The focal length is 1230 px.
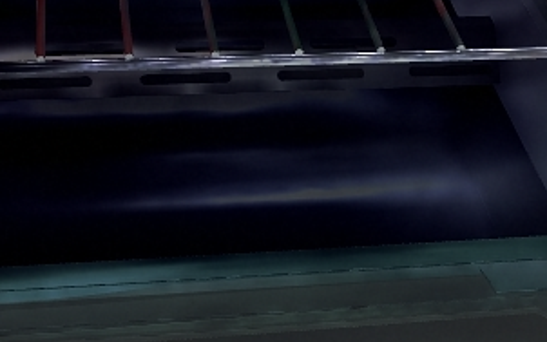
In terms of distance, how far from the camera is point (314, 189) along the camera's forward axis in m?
0.332

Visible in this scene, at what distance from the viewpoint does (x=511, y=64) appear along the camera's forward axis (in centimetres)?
34.5

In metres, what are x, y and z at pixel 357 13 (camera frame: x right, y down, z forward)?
(0.028, -0.052, 0.411)

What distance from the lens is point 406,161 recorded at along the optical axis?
13.54 inches

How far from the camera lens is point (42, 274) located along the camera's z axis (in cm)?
28.8

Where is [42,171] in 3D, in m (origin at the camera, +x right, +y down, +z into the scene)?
(-0.062, 0.000, 0.333)

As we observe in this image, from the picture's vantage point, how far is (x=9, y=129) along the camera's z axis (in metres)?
0.348

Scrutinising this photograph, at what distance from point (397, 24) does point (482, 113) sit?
3.6cm

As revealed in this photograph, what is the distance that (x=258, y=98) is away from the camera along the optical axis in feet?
1.203

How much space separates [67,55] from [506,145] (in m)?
0.124

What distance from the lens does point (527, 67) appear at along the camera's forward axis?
1.089ft

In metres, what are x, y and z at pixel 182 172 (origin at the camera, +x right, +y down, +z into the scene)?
(-0.025, 0.001, 0.335)

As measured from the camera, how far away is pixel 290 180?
1.098 feet

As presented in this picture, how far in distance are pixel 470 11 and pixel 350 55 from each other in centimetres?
12.4

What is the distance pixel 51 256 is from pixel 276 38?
0.301 feet

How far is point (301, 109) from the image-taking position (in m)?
0.363
